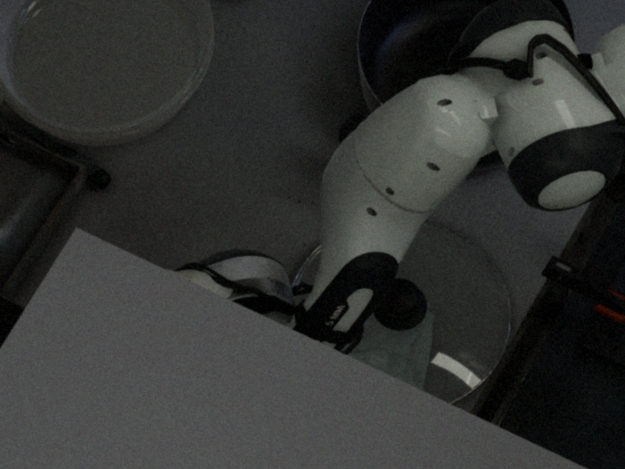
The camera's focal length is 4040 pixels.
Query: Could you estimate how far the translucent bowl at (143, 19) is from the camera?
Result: about 4.63m
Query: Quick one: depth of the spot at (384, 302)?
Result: about 4.41m
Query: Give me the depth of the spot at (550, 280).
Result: about 4.50m
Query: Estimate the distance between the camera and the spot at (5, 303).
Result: about 3.56m
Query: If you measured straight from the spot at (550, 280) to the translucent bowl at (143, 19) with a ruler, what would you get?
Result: about 0.56m
